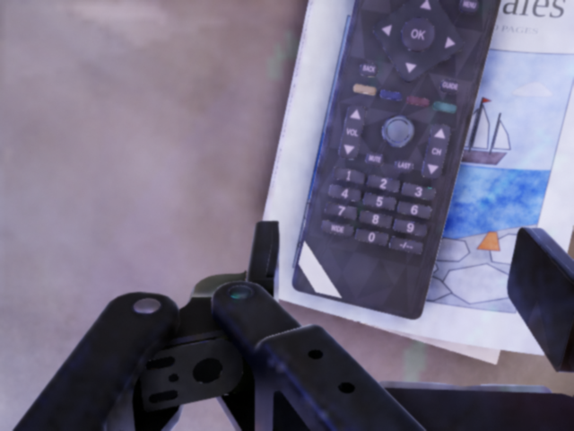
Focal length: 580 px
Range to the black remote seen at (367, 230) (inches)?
9.2
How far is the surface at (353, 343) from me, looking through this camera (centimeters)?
29.3
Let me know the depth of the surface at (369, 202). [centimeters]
23.2
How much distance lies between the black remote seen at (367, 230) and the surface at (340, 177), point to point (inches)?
0.9
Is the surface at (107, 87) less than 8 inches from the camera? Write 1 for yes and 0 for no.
0
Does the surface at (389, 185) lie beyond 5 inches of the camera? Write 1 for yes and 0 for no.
1
